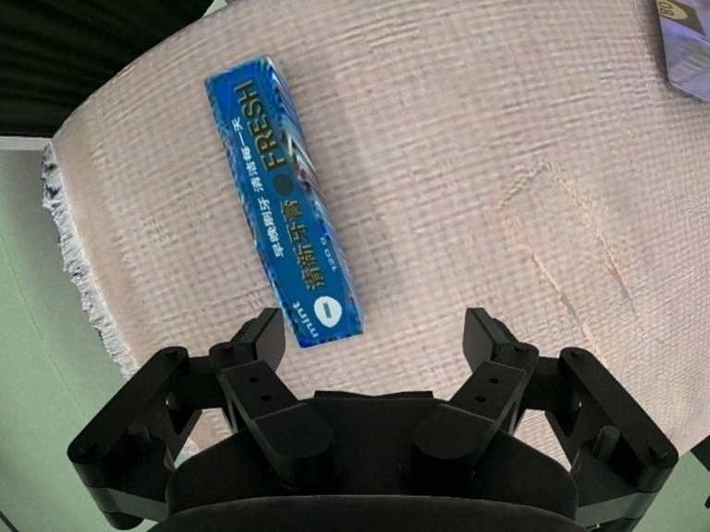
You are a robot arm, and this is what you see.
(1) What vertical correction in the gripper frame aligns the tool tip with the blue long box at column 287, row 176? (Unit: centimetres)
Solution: It's 6.5 cm up in the gripper's frame.
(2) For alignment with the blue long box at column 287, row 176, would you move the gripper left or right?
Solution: Left, judging by the image.
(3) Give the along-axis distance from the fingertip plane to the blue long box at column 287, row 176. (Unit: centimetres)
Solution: 8.9 cm more.
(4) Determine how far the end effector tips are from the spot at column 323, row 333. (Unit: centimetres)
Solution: 10.4 cm.
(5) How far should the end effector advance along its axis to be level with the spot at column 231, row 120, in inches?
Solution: 3.5 in forward.
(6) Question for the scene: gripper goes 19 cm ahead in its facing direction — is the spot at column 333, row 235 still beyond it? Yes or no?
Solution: no
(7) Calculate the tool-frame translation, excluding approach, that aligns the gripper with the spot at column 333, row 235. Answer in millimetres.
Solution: Go 30 mm left and 22 mm up.
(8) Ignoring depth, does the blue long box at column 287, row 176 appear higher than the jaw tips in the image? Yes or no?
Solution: Yes.
